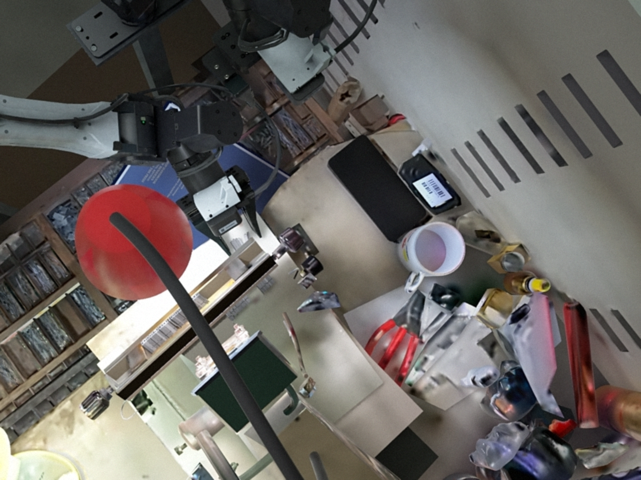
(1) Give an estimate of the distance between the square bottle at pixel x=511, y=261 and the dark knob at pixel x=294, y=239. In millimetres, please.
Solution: 374 mm
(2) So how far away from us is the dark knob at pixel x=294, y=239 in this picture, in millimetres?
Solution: 929 mm
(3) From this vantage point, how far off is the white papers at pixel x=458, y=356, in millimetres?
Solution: 1209 mm
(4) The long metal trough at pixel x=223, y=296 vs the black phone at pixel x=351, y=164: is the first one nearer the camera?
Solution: yes
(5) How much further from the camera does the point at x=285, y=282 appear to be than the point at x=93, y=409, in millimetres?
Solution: 195 mm
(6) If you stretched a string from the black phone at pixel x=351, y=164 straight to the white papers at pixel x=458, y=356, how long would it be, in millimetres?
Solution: 358 mm
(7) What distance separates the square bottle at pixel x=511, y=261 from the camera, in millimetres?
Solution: 1119 mm
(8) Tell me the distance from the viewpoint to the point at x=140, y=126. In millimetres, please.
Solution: 924 mm
